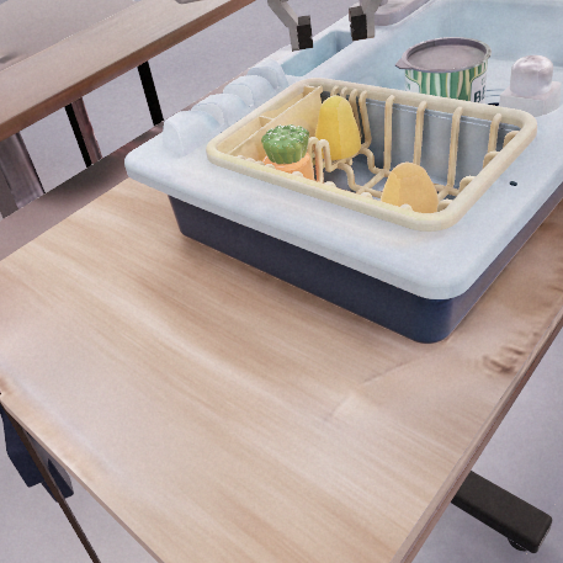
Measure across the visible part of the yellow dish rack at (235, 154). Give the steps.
Real size ≈ 18.6 cm
Edges: (225, 129), (500, 175)
Size in the image = sqrt((500 - 225)^2 + (175 - 129)^2) = 279 px
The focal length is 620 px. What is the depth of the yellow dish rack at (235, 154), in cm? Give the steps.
Distance = focal length * real size / size in the image = 620 * 18.6 / 279 = 41.3 cm
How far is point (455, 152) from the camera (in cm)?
42.1
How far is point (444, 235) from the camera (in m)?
0.322
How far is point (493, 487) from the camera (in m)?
0.939
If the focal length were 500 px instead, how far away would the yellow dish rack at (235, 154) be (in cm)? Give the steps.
Distance = focal length * real size / size in the image = 500 * 18.6 / 279 = 33.3 cm
